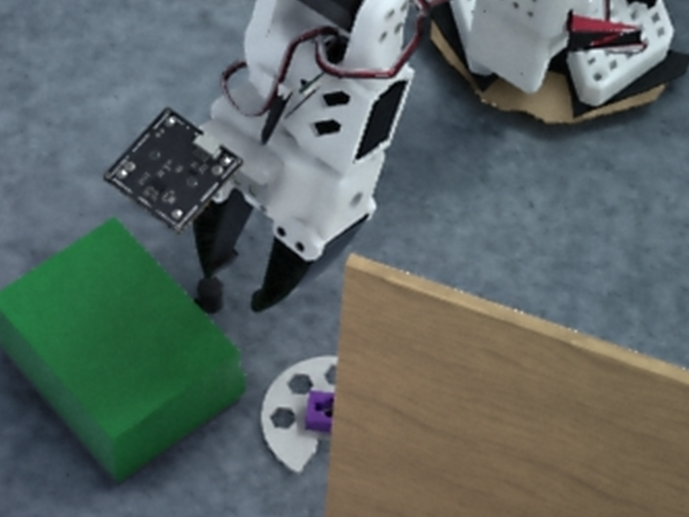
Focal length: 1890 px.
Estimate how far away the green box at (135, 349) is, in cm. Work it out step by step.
Real size: about 10.3 cm
Opposite edges: (64, 247), (194, 433)
Apparent size = sqrt((194 - 64)^2 + (433 - 247)^2) = 227 px
Distance = focal length * real size / apparent size = 1890 * 10.3 / 227 = 85.8 cm
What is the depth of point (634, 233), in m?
0.904
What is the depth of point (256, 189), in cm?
74.9
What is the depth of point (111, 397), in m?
0.818
